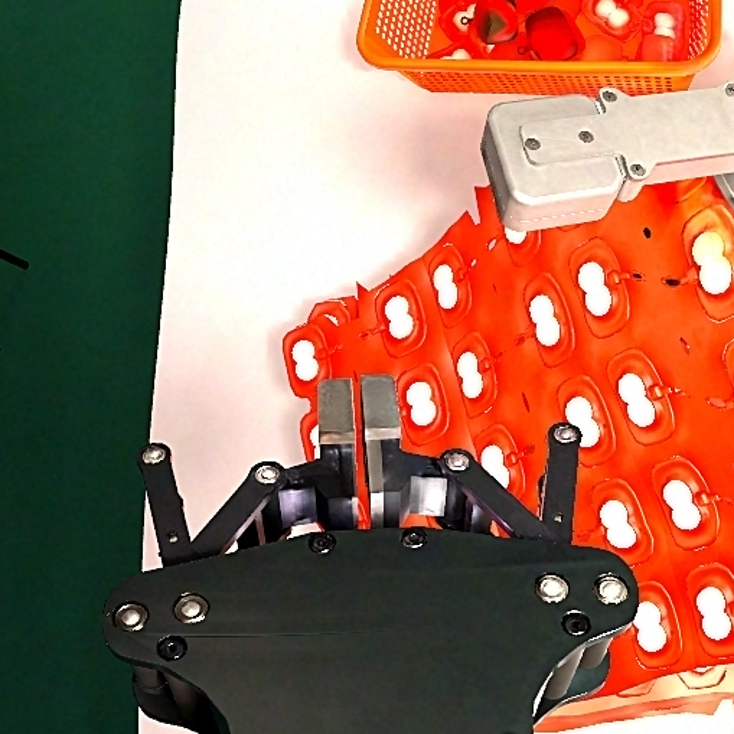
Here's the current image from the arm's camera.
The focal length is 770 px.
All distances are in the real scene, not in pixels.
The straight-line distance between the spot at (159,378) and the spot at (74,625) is 1182 mm.
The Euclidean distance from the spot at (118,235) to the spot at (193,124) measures 1125 mm.
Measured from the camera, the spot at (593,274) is 371 mm away.
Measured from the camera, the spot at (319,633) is 118 mm away.
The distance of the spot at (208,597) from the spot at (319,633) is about 20 mm.
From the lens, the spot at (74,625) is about 1571 mm away.
